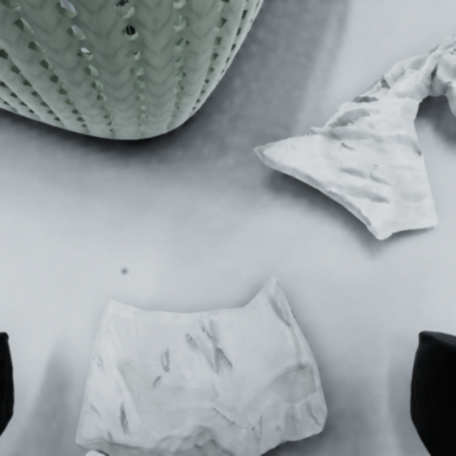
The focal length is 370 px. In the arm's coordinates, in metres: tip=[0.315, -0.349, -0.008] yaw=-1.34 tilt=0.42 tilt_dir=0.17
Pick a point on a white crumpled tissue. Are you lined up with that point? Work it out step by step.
White crumpled tissue: at (181, 405)
Spot straight below the gripper: (214, 373)
Gap right in the image ≈ -0.009 m
Gap up in the image ≈ -0.008 m
Image right, in the arm's axes = (cos(yaw), sin(yaw)) = (cos(-1.34), sin(-1.34)) = (0.229, -0.973)
Image up, in the arm's axes = (-sin(yaw), cos(yaw)) = (0.973, 0.229)
Move = gap right · image right + gap up · image up = -0.009 · (0.229, -0.973) + (-0.008) · (0.973, 0.229) = (-0.010, 0.007) m
Goal = tip + move = (0.315, -0.349) + (-0.010, 0.007) = (0.305, -0.342) m
Length of the move = √((-0.010)² + 0.007²) = 0.012 m
Lined up (within 0.02 m)? 0.012 < 0.02, so yes
